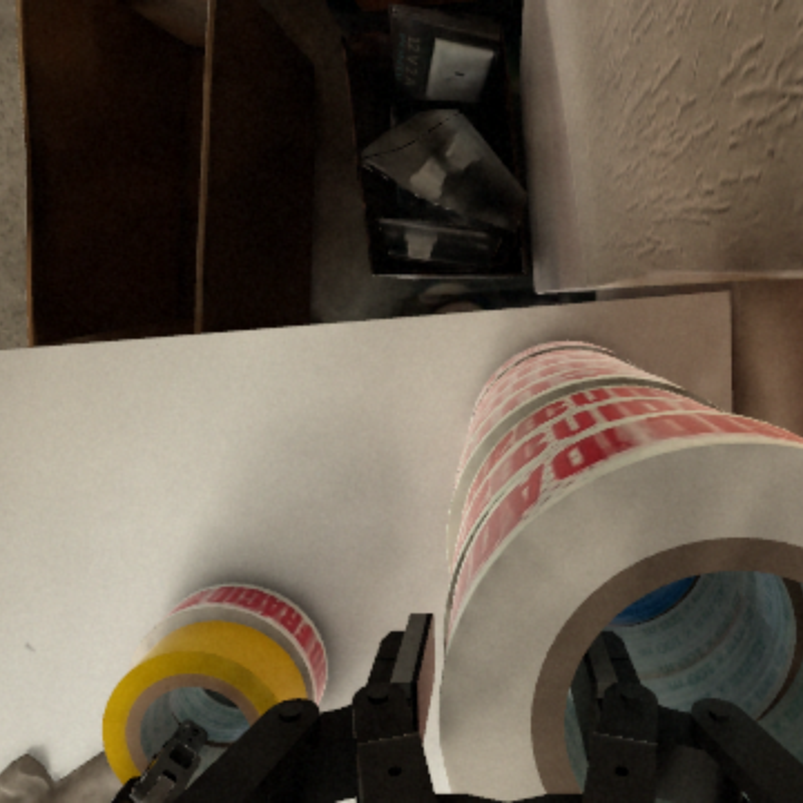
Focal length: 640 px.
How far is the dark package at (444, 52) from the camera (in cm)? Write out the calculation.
Physical span ~ 14.0 cm
Endpoints: (393, 52), (497, 54)
Span in pixels = sqrt((497 - 393)**2 + (54 - 52)**2) = 104 px
Depth = focal length * physical span / span in pixels = 640 * 14.0 / 104 = 86.2 cm
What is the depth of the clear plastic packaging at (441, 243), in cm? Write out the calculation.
Physical span ~ 16.1 cm
Endpoints: (383, 237), (497, 250)
Span in pixels = sqrt((497 - 383)**2 + (250 - 237)**2) = 115 px
Depth = focal length * physical span / span in pixels = 640 * 16.1 / 115 = 89.6 cm
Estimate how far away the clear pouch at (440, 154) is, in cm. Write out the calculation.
Physical span ~ 20.9 cm
Endpoints: (389, 129), (526, 197)
Span in pixels = sqrt((526 - 389)**2 + (197 - 129)**2) = 153 px
Depth = focal length * physical span / span in pixels = 640 * 20.9 / 153 = 87.4 cm
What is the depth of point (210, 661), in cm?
43.2
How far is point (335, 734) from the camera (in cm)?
14.1
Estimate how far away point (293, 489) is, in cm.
49.8
